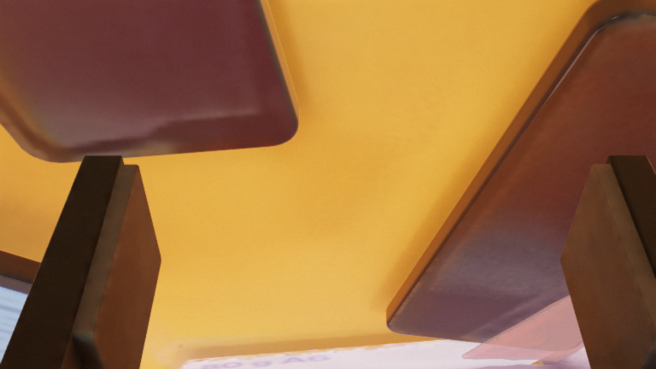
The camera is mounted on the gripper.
The depth of the point at (571, 60) is 163 millimeters.
From the camera's viewpoint, the farther of the point at (108, 176) and the point at (215, 56) is the point at (215, 56).
From the look of it, the point at (16, 279) is 223 millimeters from the camera.
Along the camera's viewing axis, the point at (111, 17) is 155 millimeters out.
From the lens, the point at (154, 48) is about 163 millimeters away.
The estimated depth of the point at (108, 267) from the camera is 114 millimeters.
